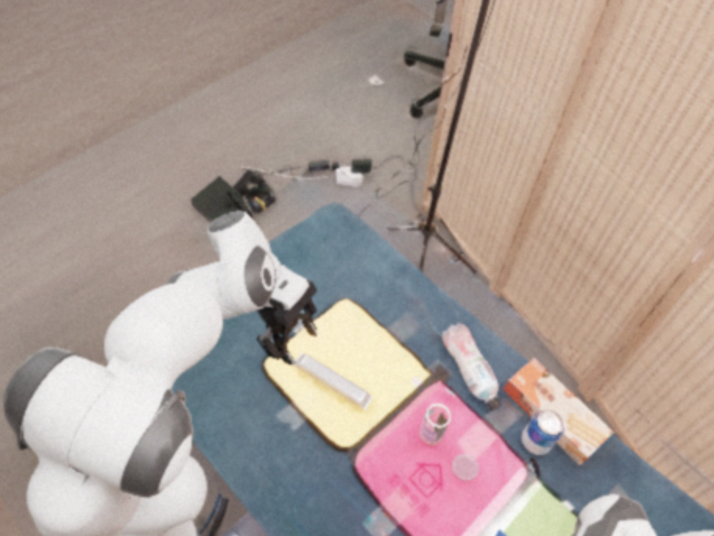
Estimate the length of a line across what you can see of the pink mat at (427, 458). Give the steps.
Real span ≈ 26.2 cm
Endpoints: (385, 424), (486, 506)
Span in the image = sqrt((486 - 385)^2 + (506 - 424)^2) = 130 px
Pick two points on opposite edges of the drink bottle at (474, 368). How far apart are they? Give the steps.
Real span ≈ 18.4 cm
Endpoints: (451, 325), (491, 398)
Span in the image = sqrt((491 - 451)^2 + (398 - 325)^2) = 83 px
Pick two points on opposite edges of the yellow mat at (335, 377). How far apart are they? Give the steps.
Real span ≈ 39.8 cm
Endpoints: (280, 419), (413, 319)
Span in the image = sqrt((413 - 280)^2 + (419 - 319)^2) = 166 px
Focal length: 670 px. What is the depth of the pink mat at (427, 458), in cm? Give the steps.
Distance = focal length * real span / span in the image = 670 * 26.2 / 130 = 135.0 cm
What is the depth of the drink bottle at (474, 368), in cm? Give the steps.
Distance = focal length * real span / span in the image = 670 * 18.4 / 83 = 148.5 cm
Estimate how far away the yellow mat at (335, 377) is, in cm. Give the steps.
Distance = focal length * real span / span in the image = 670 * 39.8 / 166 = 160.6 cm
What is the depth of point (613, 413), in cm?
216.1
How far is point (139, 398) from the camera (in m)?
0.737
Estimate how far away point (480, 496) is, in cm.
137.4
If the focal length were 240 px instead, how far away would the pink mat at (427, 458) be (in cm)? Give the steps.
Distance = focal length * real span / span in the image = 240 * 26.2 / 130 = 48.4 cm
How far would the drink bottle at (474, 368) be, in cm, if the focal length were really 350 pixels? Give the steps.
Distance = focal length * real span / span in the image = 350 * 18.4 / 83 = 77.6 cm
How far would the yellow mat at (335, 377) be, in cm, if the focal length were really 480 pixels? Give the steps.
Distance = focal length * real span / span in the image = 480 * 39.8 / 166 = 115.1 cm
